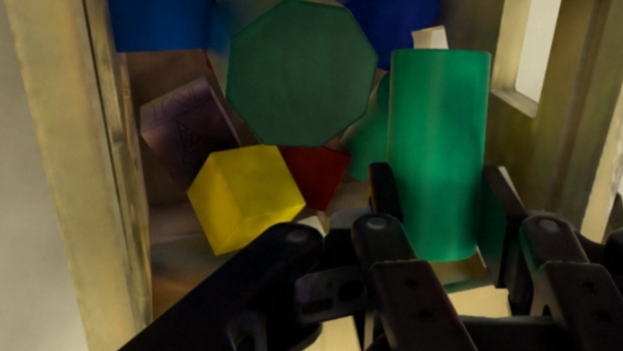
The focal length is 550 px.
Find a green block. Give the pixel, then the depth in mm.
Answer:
(438, 184), 152 mm

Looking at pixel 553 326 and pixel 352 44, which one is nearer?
pixel 553 326

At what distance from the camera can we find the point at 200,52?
0.229m

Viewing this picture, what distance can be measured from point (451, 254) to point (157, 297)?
10.7 cm

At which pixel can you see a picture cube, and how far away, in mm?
[181, 112], 209 mm

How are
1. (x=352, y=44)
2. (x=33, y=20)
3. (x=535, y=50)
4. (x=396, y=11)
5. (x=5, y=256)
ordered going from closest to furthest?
1. (x=33, y=20)
2. (x=352, y=44)
3. (x=396, y=11)
4. (x=5, y=256)
5. (x=535, y=50)

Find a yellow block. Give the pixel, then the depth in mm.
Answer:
(242, 202), 200 mm

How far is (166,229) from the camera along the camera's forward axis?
23.9cm

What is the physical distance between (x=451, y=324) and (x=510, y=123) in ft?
0.357

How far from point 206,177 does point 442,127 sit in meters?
0.098

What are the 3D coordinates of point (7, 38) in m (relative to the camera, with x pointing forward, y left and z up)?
(0.221, 0.117, 0.053)

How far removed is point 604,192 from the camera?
147 millimetres

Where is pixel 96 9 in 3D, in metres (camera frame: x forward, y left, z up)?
(0.143, 0.054, 0.042)

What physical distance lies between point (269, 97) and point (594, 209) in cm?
9.5

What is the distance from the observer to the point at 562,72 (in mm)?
151

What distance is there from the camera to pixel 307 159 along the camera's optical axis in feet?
0.758

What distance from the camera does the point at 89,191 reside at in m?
0.108

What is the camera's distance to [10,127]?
0.237 metres

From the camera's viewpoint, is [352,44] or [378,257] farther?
[352,44]

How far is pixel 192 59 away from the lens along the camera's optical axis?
230mm
